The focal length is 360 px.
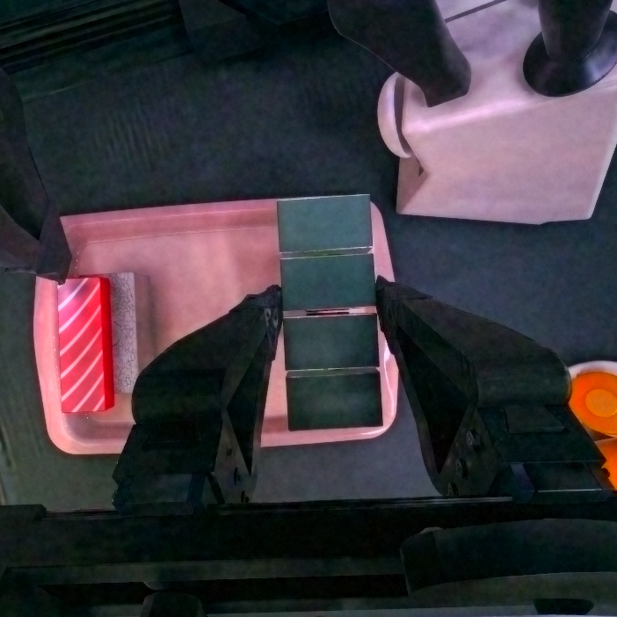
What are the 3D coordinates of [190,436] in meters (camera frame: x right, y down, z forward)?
(-0.025, 0.027, 0.075)

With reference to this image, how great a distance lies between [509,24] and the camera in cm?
11.1

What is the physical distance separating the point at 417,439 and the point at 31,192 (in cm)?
23.2

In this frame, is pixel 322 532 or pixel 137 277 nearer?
pixel 322 532

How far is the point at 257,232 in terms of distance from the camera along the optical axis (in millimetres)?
230

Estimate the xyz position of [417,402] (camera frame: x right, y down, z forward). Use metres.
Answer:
(0.035, 0.030, 0.114)

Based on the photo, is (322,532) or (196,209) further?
(196,209)

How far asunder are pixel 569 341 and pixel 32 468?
1.174 feet

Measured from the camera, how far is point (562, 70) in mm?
98

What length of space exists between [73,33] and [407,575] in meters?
0.317

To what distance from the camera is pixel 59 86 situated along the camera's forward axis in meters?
0.237

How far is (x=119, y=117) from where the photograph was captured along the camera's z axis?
235 mm

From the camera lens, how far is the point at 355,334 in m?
0.138

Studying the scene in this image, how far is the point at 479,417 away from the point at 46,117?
0.307 metres

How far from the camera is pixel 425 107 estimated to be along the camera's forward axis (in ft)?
0.407

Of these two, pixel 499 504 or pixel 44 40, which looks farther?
pixel 44 40

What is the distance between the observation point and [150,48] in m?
0.237
